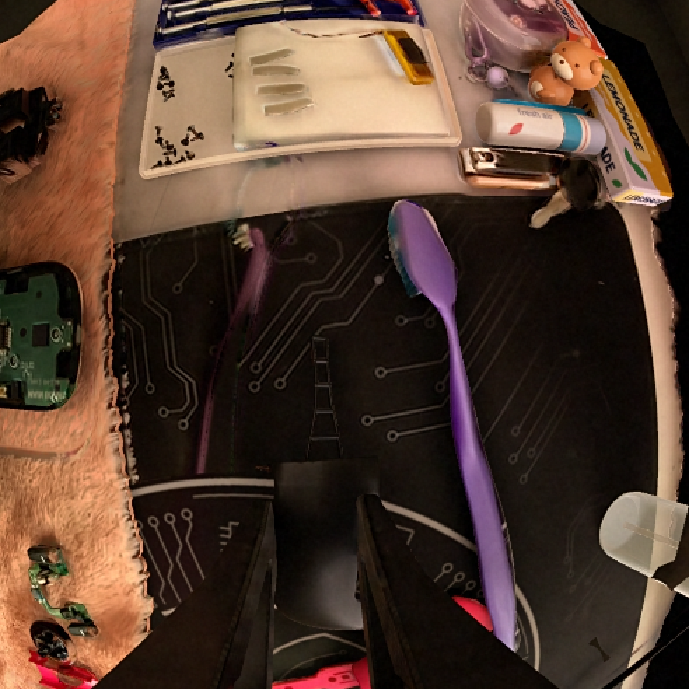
(1) Tell me the distance from the viewpoint to the point at x=474, y=202. Roughly is fine. Tell me briefly.
Solution: Roughly 13cm from the viewpoint.
(2) Depth to the black scroll wheel at x=52, y=643, please. Roughly is fine. Tell me briefly.
Solution: 10cm, roughly.
(3) Estimate the depth separation of the point at x=614, y=580 relative to the black cover at x=321, y=601. Roughly is fine. Tell me briefly.
Solution: Around 3cm deeper.
(4) is the point at x=537, y=179 more distant from the lens than the purple toothbrush at x=427, y=270
True or false?
Solution: True
(5) the depth at the point at x=83, y=524? Roughly is fine. Tell me briefly.
Solution: I'd estimate 11cm.
